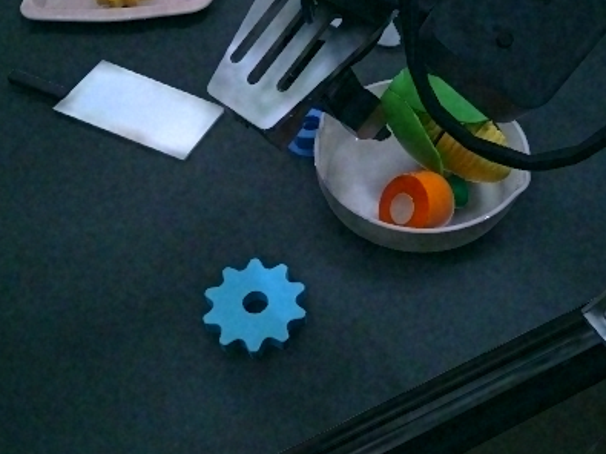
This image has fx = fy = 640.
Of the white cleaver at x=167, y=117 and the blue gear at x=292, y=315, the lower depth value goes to the blue gear.
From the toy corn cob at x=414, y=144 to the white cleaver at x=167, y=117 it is 0.170m.
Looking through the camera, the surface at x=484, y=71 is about 0.200m away.
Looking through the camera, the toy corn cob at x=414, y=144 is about 0.341m away.
